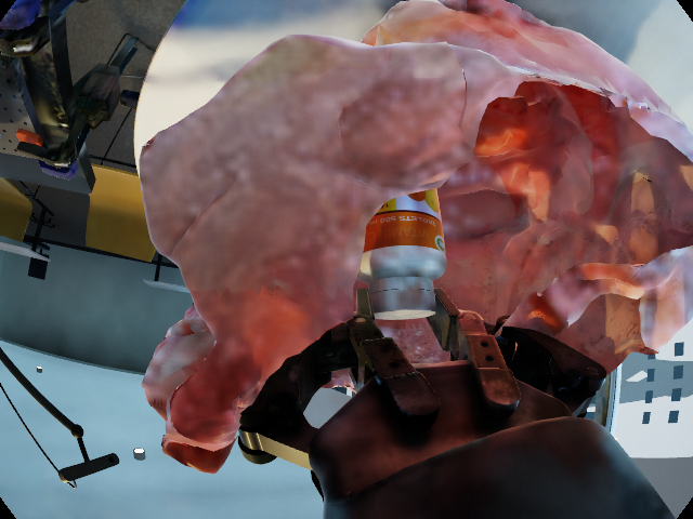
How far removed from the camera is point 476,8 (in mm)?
77

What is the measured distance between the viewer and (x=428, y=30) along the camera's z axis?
0.071 m

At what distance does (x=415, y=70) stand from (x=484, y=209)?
0.777ft

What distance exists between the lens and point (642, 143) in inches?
3.02

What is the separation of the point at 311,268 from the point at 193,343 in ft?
0.212

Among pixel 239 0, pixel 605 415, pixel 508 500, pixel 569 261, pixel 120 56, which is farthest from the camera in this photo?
pixel 605 415

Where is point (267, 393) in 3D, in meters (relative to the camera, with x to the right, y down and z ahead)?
(-0.023, 0.040, 0.077)

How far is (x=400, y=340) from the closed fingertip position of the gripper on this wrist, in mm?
38

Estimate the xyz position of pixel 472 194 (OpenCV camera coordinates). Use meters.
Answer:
(0.111, -0.058, 0.235)

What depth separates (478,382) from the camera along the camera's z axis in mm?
76

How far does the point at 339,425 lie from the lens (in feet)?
0.228

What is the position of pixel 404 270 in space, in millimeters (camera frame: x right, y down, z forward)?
(30, 6, 147)

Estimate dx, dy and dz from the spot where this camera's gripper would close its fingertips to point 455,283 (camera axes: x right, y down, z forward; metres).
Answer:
(0.063, -0.005, 0.066)

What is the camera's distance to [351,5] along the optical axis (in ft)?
0.288

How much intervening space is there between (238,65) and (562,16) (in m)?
0.159

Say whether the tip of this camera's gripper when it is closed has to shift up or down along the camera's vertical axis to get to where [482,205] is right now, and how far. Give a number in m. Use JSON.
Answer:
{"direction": "up", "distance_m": 0.075}

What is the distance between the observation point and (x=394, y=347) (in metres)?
0.095

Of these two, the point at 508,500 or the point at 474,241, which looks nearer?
the point at 508,500

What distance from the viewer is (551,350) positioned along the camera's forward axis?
9.2 cm

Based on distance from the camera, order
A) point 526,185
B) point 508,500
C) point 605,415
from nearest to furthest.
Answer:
point 508,500 → point 526,185 → point 605,415

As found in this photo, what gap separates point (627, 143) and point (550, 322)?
3.97 inches

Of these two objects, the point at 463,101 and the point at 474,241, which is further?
the point at 474,241

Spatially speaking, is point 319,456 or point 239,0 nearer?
point 319,456

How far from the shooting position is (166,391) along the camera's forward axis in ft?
0.223

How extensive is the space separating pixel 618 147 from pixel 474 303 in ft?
0.498

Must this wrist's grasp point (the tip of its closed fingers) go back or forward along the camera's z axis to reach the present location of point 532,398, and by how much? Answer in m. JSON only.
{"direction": "back", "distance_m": 0.098}

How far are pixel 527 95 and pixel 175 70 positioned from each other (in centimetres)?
18.6
